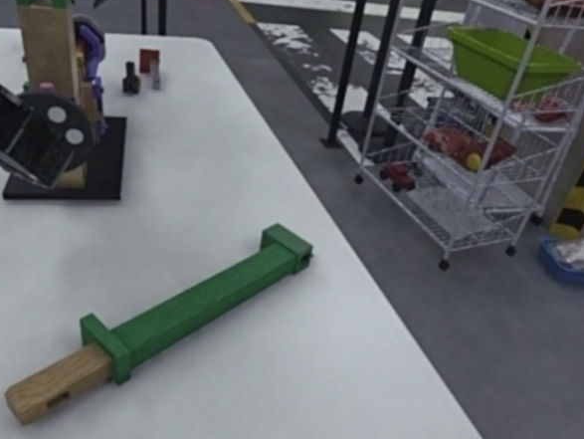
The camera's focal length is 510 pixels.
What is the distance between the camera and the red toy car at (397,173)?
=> 213.0 centimetres, roughly.
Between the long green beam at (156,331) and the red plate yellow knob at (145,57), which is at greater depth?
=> It would be the red plate yellow knob.
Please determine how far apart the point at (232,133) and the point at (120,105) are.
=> 20.0 centimetres
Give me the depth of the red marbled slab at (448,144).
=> Looks like 183.2 centimetres.
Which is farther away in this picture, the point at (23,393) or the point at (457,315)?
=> My answer is the point at (457,315).
